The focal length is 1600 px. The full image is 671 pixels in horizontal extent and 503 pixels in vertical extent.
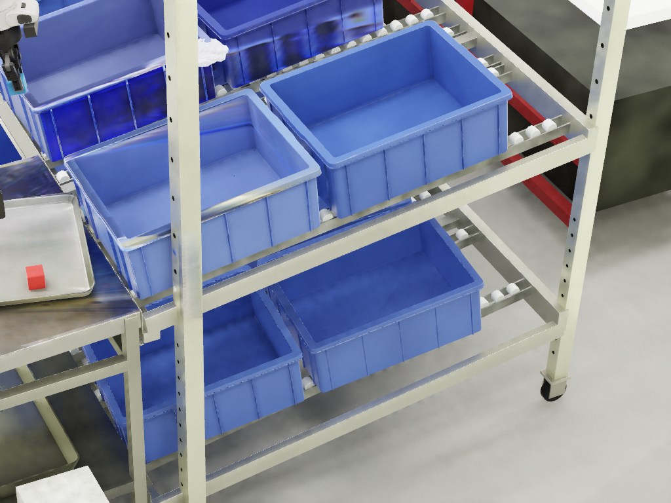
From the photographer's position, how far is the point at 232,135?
12.239 ft

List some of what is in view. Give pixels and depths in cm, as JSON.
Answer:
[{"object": "red block", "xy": [38, 276], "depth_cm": 339.7}, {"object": "blue bin", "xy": [403, 84], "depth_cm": 389.7}]

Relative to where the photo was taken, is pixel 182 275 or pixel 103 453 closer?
pixel 182 275

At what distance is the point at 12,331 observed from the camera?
10.865 ft

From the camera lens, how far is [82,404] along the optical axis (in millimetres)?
3856

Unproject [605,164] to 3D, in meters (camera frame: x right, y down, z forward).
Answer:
(0.784, -0.253, 4.651)

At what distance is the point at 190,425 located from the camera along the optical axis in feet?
11.810

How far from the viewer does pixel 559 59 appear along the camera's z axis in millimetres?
4684

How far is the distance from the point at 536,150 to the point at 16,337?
82.82 inches

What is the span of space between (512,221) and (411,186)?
1.362 m

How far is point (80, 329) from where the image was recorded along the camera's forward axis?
3.326 m

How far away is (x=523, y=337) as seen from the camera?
405.9 centimetres

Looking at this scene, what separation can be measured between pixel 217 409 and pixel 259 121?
0.700 metres

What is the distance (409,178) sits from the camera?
3.595 metres

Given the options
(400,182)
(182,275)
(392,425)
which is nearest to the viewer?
(182,275)

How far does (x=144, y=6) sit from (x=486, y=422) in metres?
1.404

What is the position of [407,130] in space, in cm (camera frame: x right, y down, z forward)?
(15.8, -26.6, 351.5)

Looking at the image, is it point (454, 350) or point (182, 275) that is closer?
point (182, 275)
